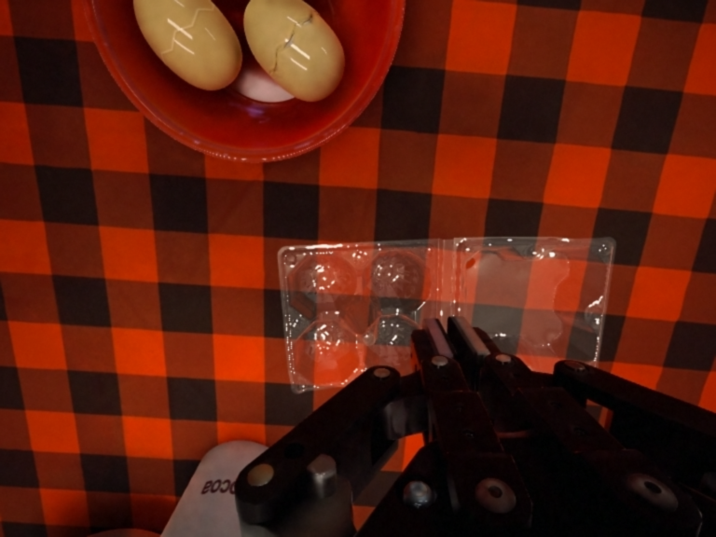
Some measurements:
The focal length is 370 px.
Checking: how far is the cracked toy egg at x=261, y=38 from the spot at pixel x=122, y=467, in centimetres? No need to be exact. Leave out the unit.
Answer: 36
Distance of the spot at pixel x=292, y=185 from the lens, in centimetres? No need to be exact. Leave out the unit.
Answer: 26
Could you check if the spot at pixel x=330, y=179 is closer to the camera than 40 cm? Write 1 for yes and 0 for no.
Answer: 1
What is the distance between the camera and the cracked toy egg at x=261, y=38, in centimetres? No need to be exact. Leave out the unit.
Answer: 20
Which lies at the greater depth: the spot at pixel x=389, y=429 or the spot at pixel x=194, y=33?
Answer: spot at pixel x=194, y=33
